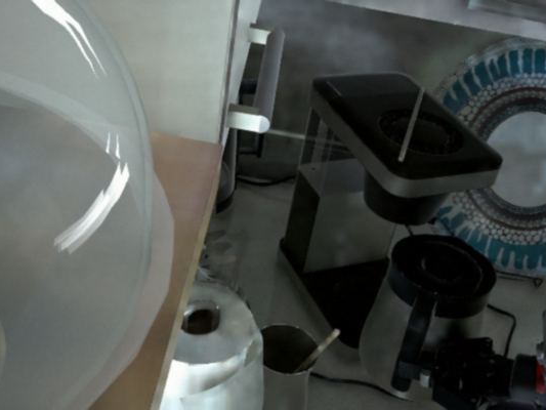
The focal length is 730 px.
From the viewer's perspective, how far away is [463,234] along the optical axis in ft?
4.247

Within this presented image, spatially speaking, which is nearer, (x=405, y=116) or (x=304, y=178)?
(x=405, y=116)

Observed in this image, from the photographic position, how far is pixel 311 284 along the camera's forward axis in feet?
3.769

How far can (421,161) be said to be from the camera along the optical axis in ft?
2.951

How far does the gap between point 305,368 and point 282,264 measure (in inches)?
13.15

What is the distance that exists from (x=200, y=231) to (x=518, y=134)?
1.000 meters

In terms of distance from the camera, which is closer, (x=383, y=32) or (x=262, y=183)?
(x=383, y=32)

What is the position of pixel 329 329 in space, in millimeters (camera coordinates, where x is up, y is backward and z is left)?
(-186, -1086, -84)

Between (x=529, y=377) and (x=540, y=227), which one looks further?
(x=540, y=227)

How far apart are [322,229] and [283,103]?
0.342 meters

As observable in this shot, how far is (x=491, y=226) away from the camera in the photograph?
1.295 meters

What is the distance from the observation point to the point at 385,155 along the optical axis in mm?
904

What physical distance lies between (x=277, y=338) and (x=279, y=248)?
33.2 centimetres

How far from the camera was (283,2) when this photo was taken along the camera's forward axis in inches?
49.70

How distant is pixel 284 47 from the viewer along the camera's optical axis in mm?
1309

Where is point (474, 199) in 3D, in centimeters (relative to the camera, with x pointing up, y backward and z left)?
(1.0, -128.9, -35.9)

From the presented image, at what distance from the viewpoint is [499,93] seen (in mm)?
1276
